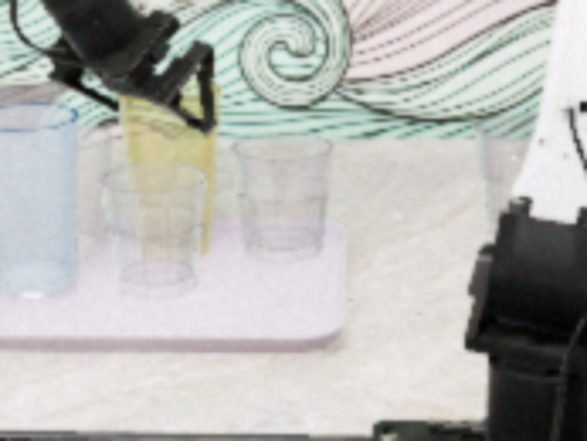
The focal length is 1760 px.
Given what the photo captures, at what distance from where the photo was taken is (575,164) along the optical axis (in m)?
1.044

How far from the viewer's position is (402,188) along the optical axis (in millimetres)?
1644

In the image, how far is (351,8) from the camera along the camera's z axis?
5.968 feet

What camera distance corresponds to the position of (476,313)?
3.521ft

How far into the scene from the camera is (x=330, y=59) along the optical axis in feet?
6.020
